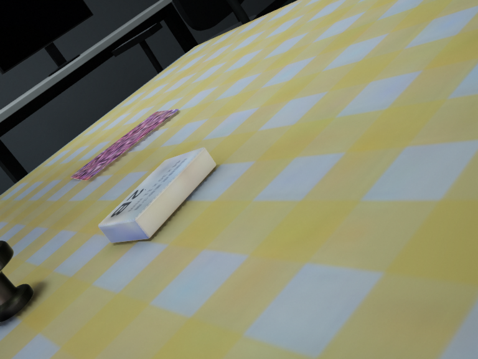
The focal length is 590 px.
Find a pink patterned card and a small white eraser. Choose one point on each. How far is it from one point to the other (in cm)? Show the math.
Pink patterned card: at (104, 161), depth ≈ 43.5 cm
Small white eraser: at (187, 166), depth ≈ 26.7 cm
Gap across the image ≈ 7.6 cm
Depth gap = 43.5 − 26.7 = 16.8 cm
Straight-line distance = √(gap across the image² + depth gap²) = √(7.6² + 16.8²) = 18.4 cm
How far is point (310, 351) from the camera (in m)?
0.130
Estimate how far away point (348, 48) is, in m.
0.322
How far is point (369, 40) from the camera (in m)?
0.313
